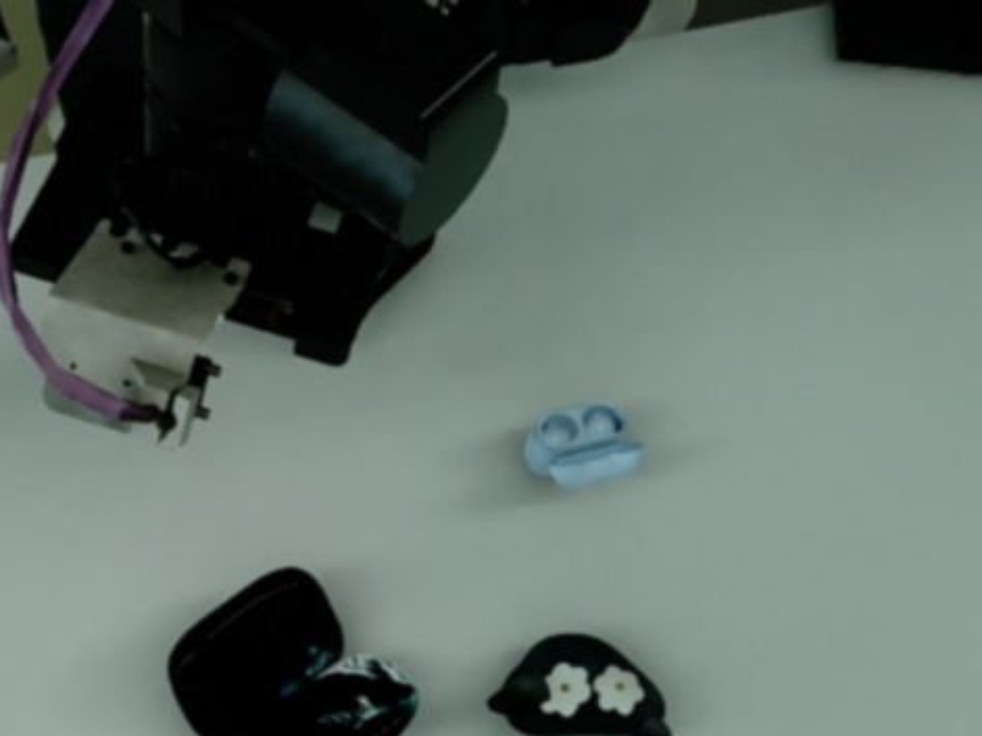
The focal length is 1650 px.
What would you say the width of the blue earbud case seen at (x=611, y=461) is in centimeters? No need to be exact. 5 cm.
From the camera, how far is the blue earbud case seen at (x=611, y=461) in centimeters? No need to be exact. 75 cm.
